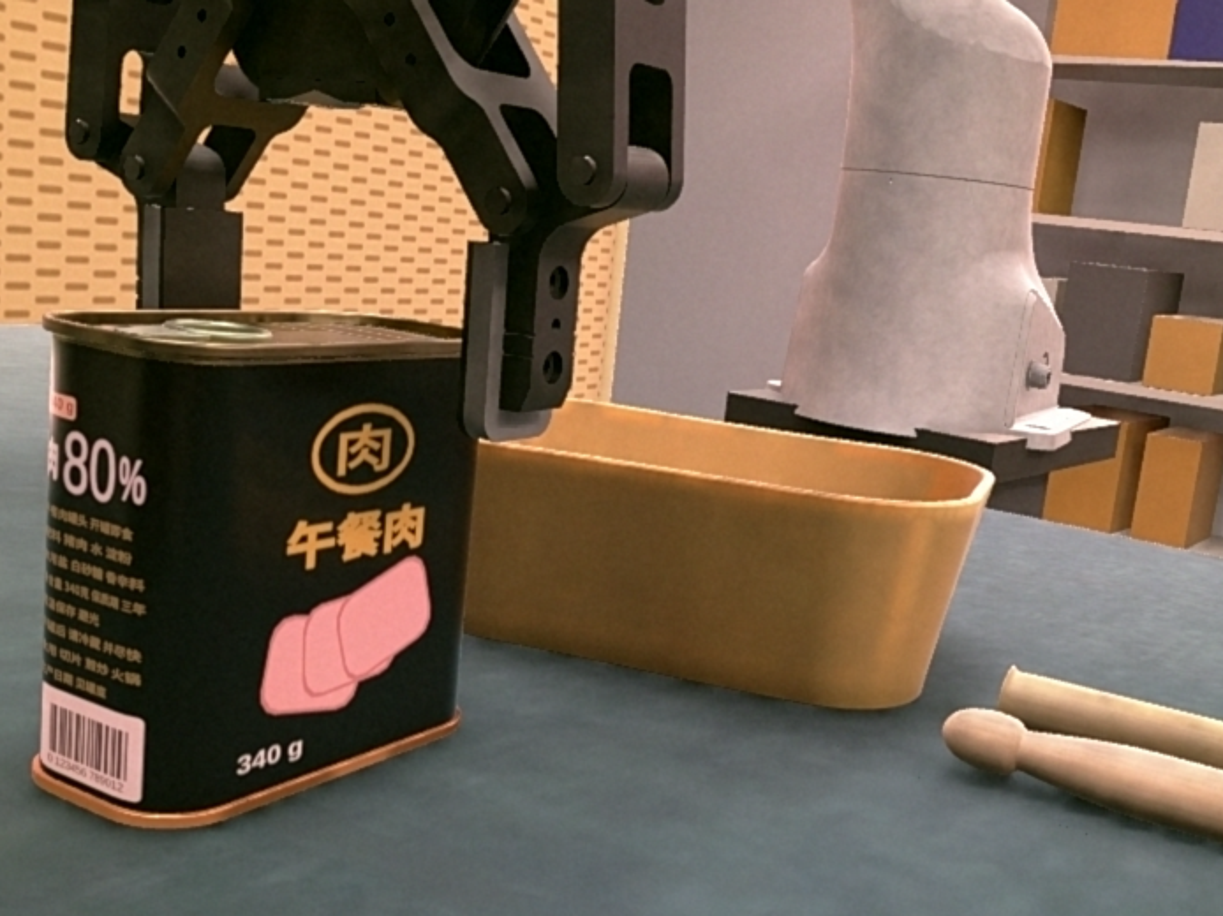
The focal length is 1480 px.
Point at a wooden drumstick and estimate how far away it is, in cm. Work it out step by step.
Position in the image: (1010, 749)
Opposite edges: (1141, 820), (1159, 754)
Apparent size = sqrt((1159 - 1141)^2 + (820 - 754)^2) = 68 px
Actual size: about 1.5 cm
Distance = focal length * actual size / apparent size = 1480 * 1.5 / 68 = 32.6 cm
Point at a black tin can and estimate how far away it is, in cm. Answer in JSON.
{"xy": [229, 471], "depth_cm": 26.6}
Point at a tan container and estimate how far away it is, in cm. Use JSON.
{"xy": [628, 568], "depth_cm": 38.9}
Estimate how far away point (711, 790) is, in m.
0.322
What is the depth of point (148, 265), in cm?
31.9
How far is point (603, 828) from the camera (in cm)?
29.6
